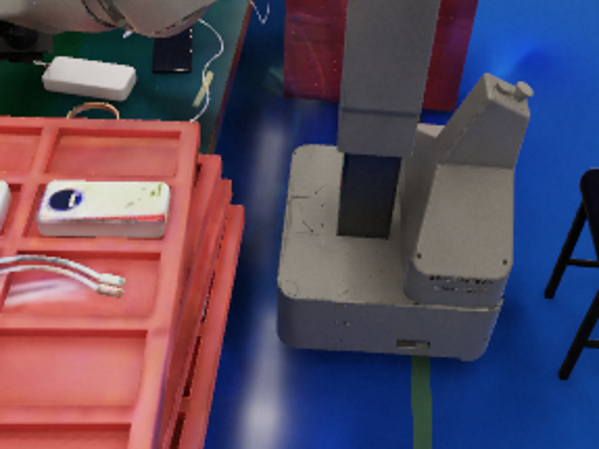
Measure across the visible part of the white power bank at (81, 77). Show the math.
True span ≈ 15.9 cm
Edge pixels: (43, 72), (133, 84)
Span in pixels = √((133 − 43)² + (84 − 72)²) = 91 px
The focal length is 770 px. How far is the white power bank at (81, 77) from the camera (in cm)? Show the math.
Depth = focal length × true span ÷ span in pixels = 770 × 15.9 ÷ 91 = 134.5 cm
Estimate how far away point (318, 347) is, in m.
1.765
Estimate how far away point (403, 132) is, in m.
1.528
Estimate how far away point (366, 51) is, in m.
1.384
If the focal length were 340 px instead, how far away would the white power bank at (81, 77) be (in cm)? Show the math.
Depth = focal length × true span ÷ span in pixels = 340 × 15.9 ÷ 91 = 59.4 cm
